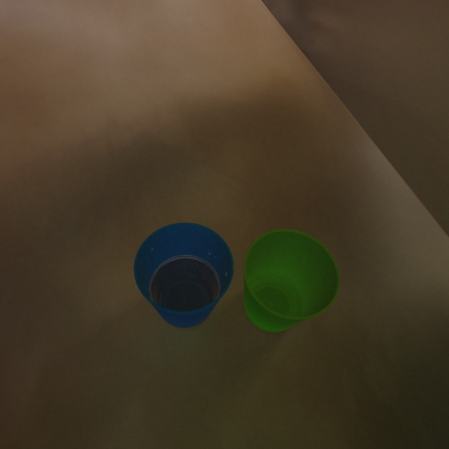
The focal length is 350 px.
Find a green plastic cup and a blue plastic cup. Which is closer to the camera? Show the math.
Green plastic cup: at (288, 291), depth ≈ 34.6 cm
Blue plastic cup: at (197, 267), depth ≈ 31.4 cm
Compare the depths: 31.4 < 34.6
Closer to the camera: blue plastic cup
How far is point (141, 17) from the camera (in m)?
0.578
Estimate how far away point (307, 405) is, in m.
0.295
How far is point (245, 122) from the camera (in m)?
0.468
